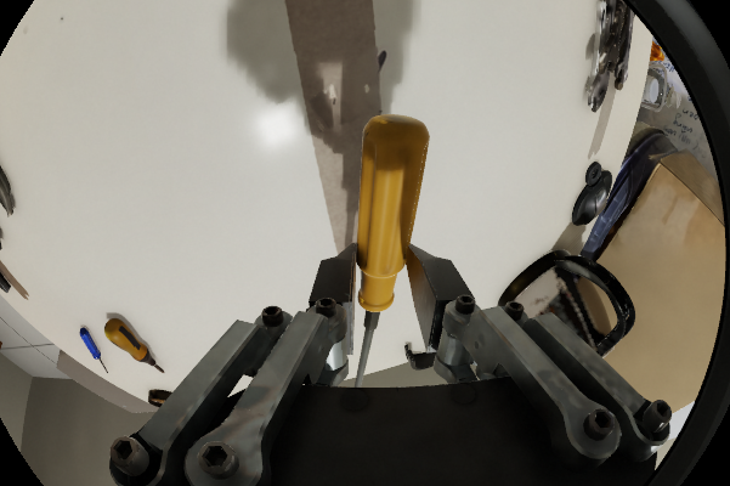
[request] Tell me the sideways offset of the dark ring spanner at (x=609, y=47) relative to the end effector. Use inches.
[reply] right 7.4
[request] how far ahead of the gripper tips is the dark ring spanner at (x=609, y=47) along its axis
Use inches. Digits only.
[reply] 1.8
[request] wrist cam: the dark ring spanner at (x=609, y=47) above or below the jaws' center line, how far
Use inches.
[reply] up 5.9
